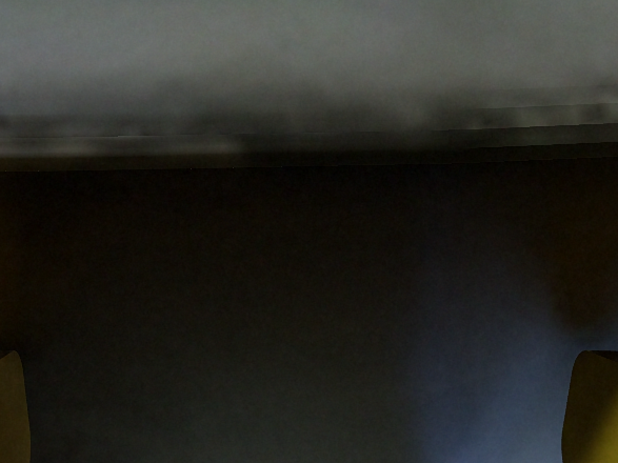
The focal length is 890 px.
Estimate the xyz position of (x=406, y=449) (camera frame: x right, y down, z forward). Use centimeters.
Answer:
(1.5, 3.4, 13.9)

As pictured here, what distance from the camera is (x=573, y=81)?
0.063m

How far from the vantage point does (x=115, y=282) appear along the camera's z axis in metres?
0.078

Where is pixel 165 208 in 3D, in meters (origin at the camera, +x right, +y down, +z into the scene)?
(-0.011, -0.002, 0.067)

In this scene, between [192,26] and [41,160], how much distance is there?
0.047 feet

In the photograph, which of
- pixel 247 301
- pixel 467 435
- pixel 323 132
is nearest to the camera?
pixel 323 132

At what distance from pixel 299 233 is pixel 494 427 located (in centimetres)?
6.8

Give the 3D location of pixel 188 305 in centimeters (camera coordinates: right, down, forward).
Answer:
(-1.1, 0.7, 8.3)

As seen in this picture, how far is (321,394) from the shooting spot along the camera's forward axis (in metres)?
0.110

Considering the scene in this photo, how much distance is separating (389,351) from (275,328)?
0.014m

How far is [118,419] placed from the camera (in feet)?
0.398

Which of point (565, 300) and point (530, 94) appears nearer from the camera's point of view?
point (530, 94)

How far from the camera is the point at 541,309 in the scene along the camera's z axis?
0.291ft

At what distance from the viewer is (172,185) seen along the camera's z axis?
0.212 feet

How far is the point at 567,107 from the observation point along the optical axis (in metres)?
0.063

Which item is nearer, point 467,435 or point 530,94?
point 530,94

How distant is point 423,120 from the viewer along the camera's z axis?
0.062m

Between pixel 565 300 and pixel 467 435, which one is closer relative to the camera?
pixel 565 300

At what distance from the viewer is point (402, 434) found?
5.11 inches

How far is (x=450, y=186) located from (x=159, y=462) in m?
0.098

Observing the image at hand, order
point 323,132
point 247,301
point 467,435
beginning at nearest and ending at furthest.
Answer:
point 323,132
point 247,301
point 467,435
